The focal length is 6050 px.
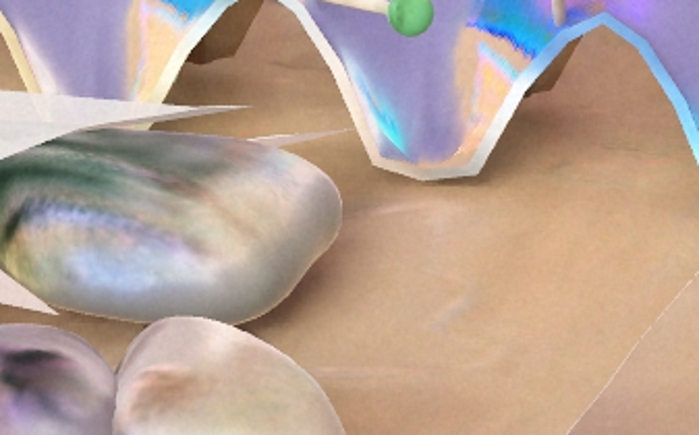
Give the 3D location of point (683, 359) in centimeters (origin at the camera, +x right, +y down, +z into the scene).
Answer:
(4.2, 1.8, 76.0)

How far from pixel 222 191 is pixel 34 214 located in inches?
0.99

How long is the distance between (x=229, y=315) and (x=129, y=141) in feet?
0.11

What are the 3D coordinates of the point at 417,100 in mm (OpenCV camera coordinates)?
(10, -17, 871)

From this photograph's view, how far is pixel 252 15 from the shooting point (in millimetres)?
915

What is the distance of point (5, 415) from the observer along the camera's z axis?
2.320 feet

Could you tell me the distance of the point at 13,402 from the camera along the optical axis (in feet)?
2.32

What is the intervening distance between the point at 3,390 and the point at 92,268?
3.32 inches

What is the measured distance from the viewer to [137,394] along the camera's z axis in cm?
70.7

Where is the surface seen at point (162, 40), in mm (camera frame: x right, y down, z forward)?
(-27, -26, 879)

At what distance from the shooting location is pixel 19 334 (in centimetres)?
71.9

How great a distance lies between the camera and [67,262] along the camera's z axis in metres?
0.79

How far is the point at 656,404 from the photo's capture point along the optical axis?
0.74m

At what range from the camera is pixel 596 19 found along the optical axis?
0.85m

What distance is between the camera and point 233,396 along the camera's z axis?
2.310ft
